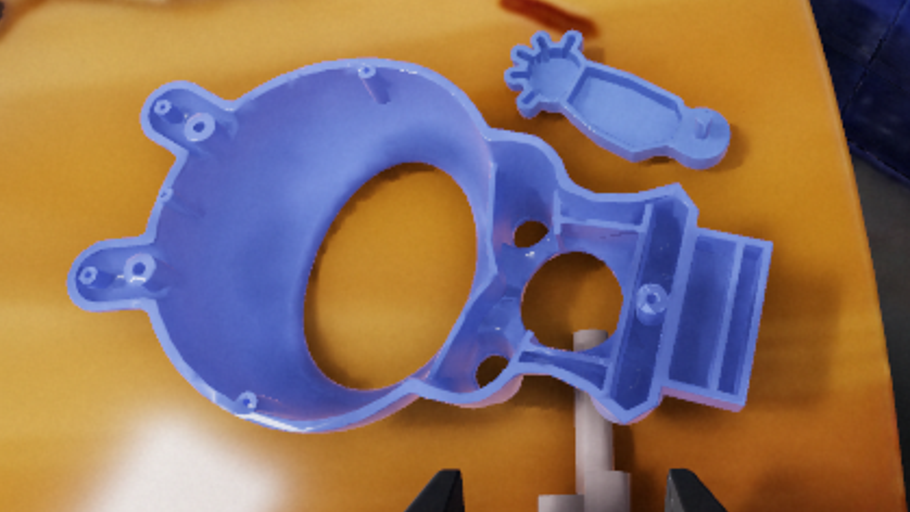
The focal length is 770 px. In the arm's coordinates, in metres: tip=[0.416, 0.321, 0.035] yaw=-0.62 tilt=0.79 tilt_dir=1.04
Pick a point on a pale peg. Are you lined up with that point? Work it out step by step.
Pale peg: at (591, 456)
Spot straight below the gripper: (574, 502)
Offset right in the image ≈ 0.003 m
Offset up in the image ≈ 0.007 m
Image right, in the arm's axes = (cos(yaw), sin(yaw)) = (cos(-0.62), sin(-0.62)) = (0.814, -0.581)
Image up, in the arm's axes = (-sin(yaw), cos(yaw)) = (0.581, 0.814)
Move = offset right × image right + offset up × image up = 0.003 × (0.814, -0.581) + 0.007 × (0.581, 0.814) = (0.007, 0.004) m
Target = tip + move = (0.416, 0.321) + (0.007, 0.004) = (0.423, 0.325) m
Length of the move = √(0.007² + 0.004²) = 0.008 m
Lined up (within 0.02 m)? 0.008 < 0.02, so yes
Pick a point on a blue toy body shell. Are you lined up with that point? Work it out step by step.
Blue toy body shell: at (229, 176)
Spot straight below the gripper: (574, 502)
Offset right in the image ≈ -0.060 m
Offset up in the image ≈ 0.054 m
Image right, in the arm's axes = (cos(yaw), sin(yaw)) = (cos(-0.62), sin(-0.62)) = (0.814, -0.581)
Image up, in the arm's axes = (-sin(yaw), cos(yaw)) = (0.581, 0.814)
Move = offset right × image right + offset up × image up = -0.060 × (0.814, -0.581) + 0.054 × (0.581, 0.814) = (-0.017, 0.079) m
Target = tip + move = (0.416, 0.321) + (-0.017, 0.079) = (0.399, 0.400) m
Length of the move = √((-0.017)² + 0.079²) = 0.081 m
Lined up (within 0.02 m)? 0.081 ≥ 0.02, so no
